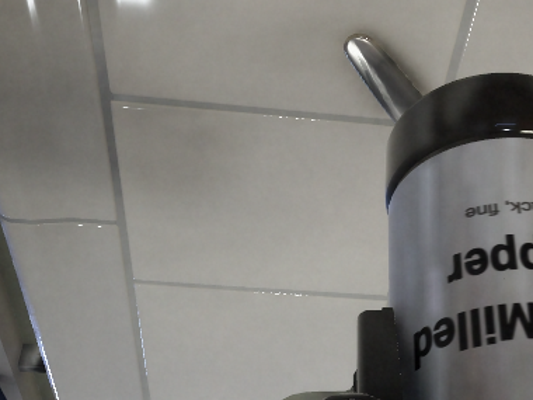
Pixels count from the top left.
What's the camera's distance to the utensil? 291 mm.
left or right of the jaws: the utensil Left.
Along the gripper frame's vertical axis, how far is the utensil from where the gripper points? 28 mm up.
